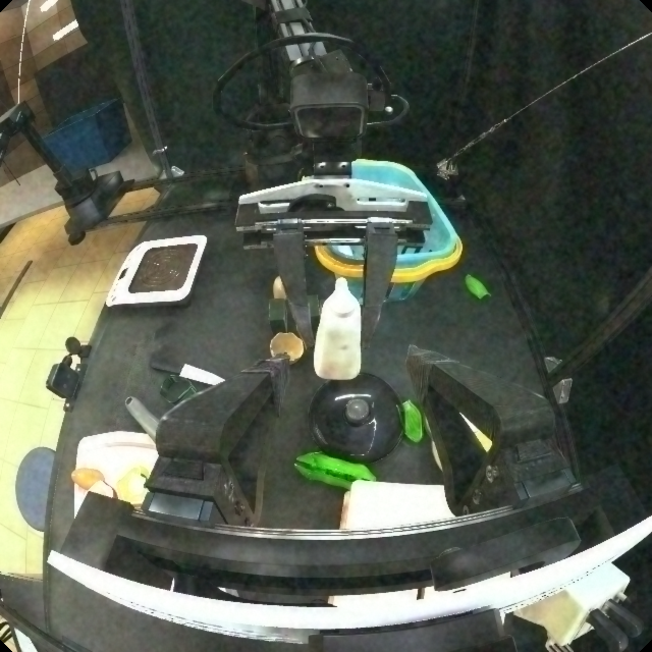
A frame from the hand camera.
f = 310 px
### Of the green toy pea pod at column 314, row 460 and the green ring at column 182, row 396, which sits deeper in the scene?
A: the green ring
B: the green toy pea pod
A: the green ring

### Less than 30 cm between the lens and the toy paring knife at column 185, row 372?
A: No
B: Yes
A: No

### How distant is the spot at pixel column 271, row 3 from the green toy pea pod at column 314, row 460?
A: 104.7 cm
B: 55.7 cm
C: 29.6 cm
D: 196.9 cm
B: 55.7 cm

### Depth to the spot at pixel column 224, row 584, please.
A: 6.3 cm
B: 14.7 cm
C: 4.1 cm
D: 9.6 cm
A: 6.3 cm

### From the camera, how far is the spot at pixel column 418, row 117?
A: 28.3 cm
B: 60.2 cm
C: 13.3 cm
D: 6.3 cm
B: 60.2 cm

